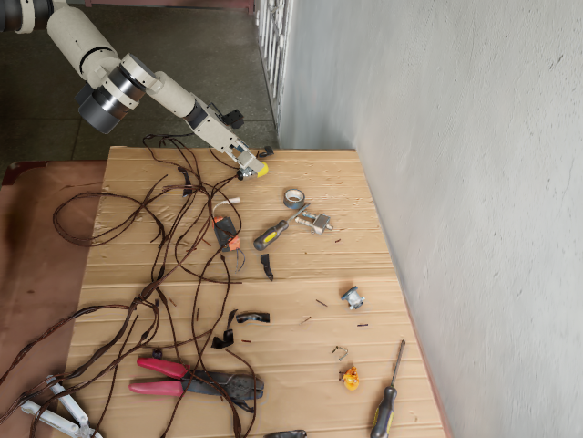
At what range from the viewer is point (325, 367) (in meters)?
0.832

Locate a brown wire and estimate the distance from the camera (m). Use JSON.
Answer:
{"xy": [160, 274], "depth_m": 0.913}

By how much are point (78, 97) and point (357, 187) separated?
1.837 ft

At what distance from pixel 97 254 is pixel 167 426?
341 millimetres

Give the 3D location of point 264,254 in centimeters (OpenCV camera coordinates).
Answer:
(-4.8, 6.3, 97.8)

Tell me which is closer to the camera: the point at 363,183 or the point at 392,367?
the point at 392,367

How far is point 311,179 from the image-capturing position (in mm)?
1143

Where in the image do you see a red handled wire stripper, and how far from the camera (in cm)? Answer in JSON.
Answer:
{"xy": [147, 387], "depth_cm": 76.8}

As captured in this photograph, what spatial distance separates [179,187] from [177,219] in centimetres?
8.3

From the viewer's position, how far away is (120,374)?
2.595ft

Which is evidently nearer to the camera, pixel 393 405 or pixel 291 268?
pixel 393 405

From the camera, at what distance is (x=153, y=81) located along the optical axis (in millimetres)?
839

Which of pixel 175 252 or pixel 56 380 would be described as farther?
pixel 175 252

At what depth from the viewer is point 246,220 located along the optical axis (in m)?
1.039

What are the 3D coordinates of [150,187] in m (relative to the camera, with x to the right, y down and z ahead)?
(-0.277, -0.062, 1.077)

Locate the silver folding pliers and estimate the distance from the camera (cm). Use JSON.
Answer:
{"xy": [66, 428], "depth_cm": 71.3}

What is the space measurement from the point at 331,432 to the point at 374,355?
0.147 meters

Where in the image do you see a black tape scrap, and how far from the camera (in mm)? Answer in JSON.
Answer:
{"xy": [266, 319], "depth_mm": 878}

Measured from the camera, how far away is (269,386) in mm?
800

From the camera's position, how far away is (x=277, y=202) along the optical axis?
1.083 metres

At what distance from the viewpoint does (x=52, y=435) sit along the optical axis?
72.0cm
